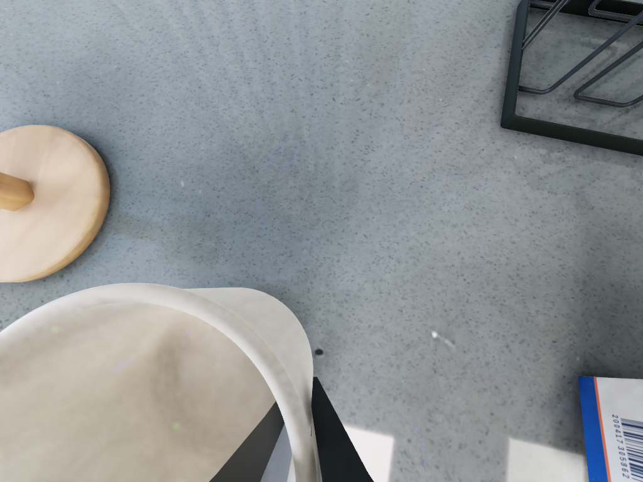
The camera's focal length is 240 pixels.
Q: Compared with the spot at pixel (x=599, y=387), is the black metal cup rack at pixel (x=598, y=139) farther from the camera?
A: yes
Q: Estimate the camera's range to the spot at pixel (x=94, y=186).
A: around 0.184 m
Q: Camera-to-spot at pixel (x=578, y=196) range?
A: around 0.182 m
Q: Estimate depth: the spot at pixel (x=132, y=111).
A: around 0.205 m
